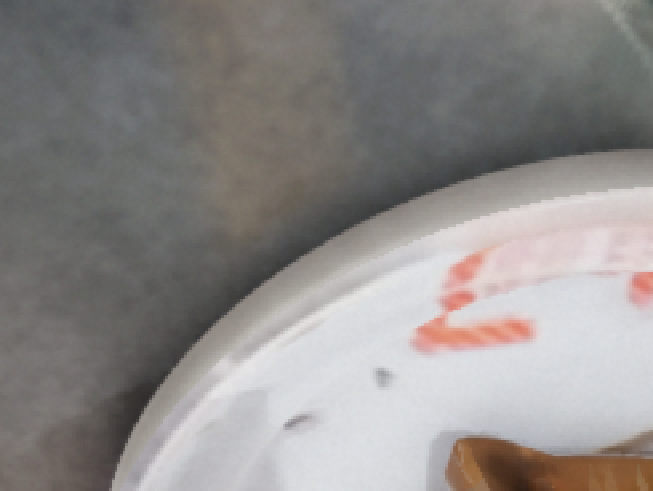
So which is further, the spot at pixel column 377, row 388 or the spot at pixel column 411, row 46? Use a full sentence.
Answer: Of the spot at pixel column 377, row 388 and the spot at pixel column 411, row 46, the one with the larger depth is the spot at pixel column 377, row 388.
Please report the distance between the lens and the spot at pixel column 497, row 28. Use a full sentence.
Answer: Measured from the camera, the spot at pixel column 497, row 28 is 5.5 in away.
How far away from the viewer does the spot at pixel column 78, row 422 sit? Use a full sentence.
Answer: The camera sees the spot at pixel column 78, row 422 at a depth of 6.7 in.
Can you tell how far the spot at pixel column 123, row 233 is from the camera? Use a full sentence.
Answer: The camera is separated from the spot at pixel column 123, row 233 by 5.9 in.
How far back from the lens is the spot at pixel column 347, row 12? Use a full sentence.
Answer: The distance from the camera to the spot at pixel column 347, row 12 is 5.3 in.
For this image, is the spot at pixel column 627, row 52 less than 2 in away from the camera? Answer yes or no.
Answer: no
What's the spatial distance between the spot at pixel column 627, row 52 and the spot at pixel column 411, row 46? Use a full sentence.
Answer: The 3D distance between the spot at pixel column 627, row 52 and the spot at pixel column 411, row 46 comes to 1.2 in.
